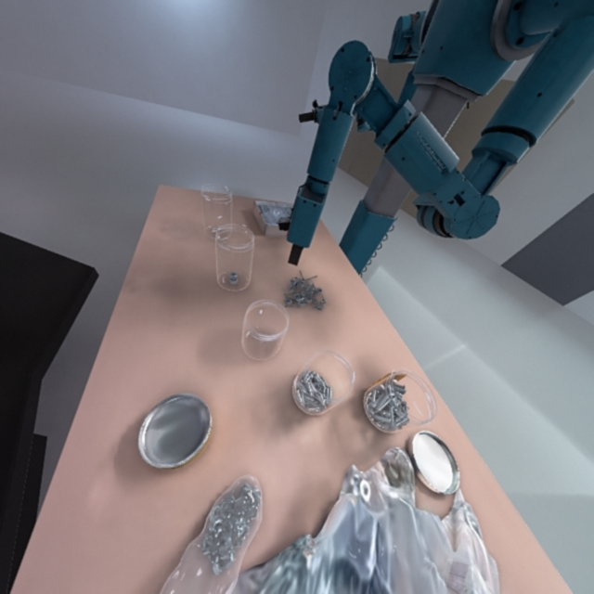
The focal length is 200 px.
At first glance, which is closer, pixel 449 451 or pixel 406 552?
pixel 406 552

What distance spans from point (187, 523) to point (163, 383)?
181 millimetres

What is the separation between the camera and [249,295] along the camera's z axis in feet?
1.637

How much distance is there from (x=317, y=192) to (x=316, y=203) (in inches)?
2.02

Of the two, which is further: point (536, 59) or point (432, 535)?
point (536, 59)

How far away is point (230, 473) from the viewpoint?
0.905ft

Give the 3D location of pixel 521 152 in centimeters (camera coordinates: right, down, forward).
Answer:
(37.2, -23.9, 32.6)

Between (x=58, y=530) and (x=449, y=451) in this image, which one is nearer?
(x=58, y=530)

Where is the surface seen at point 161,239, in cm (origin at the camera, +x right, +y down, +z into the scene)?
(-38.0, -16.1, 55.3)

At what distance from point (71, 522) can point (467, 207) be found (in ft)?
2.236

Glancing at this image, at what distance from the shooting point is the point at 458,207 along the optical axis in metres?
0.336

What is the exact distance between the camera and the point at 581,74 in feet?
0.911

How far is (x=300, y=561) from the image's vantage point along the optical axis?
22.3cm

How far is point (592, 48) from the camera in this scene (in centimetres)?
26.5

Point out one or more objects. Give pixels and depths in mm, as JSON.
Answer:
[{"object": "clear jar", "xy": [327, 363], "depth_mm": 372}, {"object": "silver lid", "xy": [431, 466], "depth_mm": 341}, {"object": "round metal container", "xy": [184, 423], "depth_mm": 277}]

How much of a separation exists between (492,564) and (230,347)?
50.4 cm

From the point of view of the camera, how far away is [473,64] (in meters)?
0.506

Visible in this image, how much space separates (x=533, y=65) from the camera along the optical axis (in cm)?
29.8
